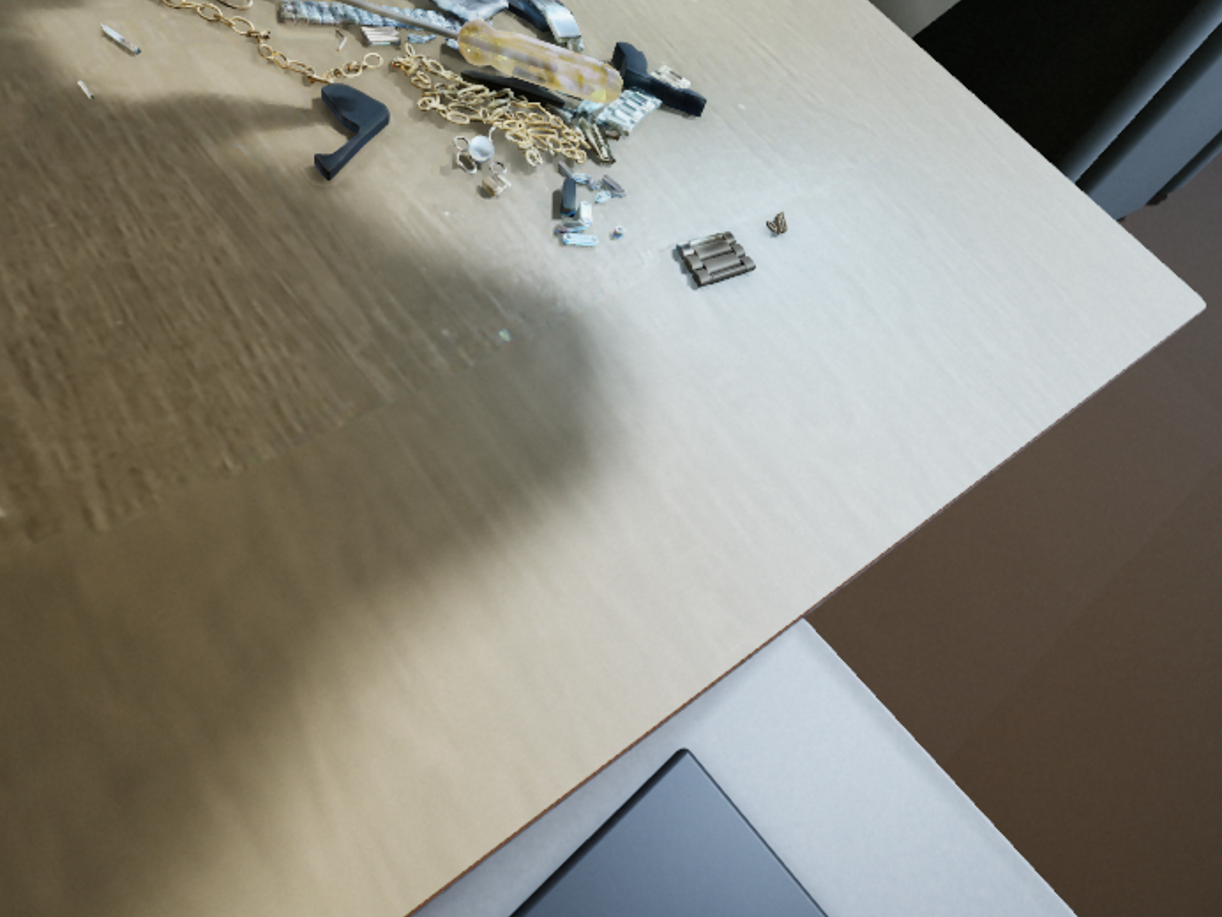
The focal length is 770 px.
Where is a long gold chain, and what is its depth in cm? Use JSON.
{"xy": [528, 142], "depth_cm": 26.8}
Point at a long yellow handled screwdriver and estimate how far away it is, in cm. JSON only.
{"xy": [599, 75], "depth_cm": 28.1}
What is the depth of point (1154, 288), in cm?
36.7
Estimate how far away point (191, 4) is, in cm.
25.4
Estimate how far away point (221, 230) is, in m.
0.213
